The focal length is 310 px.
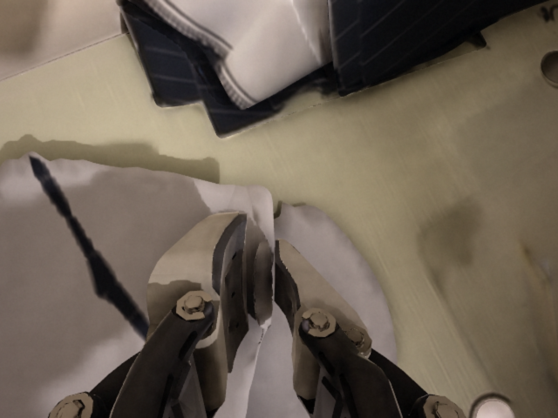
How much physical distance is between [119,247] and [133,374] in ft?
0.314

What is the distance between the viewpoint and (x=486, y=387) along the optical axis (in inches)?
6.65

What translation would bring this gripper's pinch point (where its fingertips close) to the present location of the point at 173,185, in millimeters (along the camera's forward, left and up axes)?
(12, 43, 25)

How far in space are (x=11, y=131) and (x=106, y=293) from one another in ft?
0.384

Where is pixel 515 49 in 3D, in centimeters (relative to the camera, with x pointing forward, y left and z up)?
(19.6, -14.5, 9.8)

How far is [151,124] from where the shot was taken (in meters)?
0.178

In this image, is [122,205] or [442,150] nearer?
[122,205]

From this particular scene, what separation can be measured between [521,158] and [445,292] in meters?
0.091

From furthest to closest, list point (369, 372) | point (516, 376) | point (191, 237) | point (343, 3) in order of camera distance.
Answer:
1. point (516, 376)
2. point (343, 3)
3. point (191, 237)
4. point (369, 372)

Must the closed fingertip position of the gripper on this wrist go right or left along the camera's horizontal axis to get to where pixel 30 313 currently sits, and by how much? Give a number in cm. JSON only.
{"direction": "left", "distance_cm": 11.0}

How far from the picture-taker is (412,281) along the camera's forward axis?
0.571 ft

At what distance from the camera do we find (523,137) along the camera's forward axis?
18.9 centimetres

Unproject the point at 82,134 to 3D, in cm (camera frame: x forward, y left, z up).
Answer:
(17.5, 11.4, 4.3)

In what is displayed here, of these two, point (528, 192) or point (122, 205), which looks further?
point (528, 192)

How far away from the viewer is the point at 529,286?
17.7 cm

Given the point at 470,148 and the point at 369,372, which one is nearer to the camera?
the point at 369,372

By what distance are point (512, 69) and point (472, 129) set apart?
1.87 inches

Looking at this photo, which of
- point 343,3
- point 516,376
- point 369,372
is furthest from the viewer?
point 516,376

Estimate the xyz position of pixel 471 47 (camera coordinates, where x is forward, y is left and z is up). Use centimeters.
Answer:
(19.4, -11.7, 9.9)

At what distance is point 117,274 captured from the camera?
14.2cm

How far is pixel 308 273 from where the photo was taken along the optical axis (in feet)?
0.338

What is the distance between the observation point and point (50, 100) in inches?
6.94

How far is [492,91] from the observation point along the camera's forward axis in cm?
19.1

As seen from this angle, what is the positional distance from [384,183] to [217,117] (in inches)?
4.11

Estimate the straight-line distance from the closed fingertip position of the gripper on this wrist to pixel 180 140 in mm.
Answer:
87

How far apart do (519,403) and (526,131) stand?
15.2 centimetres

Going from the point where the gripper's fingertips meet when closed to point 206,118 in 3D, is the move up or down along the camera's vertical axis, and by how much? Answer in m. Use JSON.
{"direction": "up", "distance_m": 0.067}
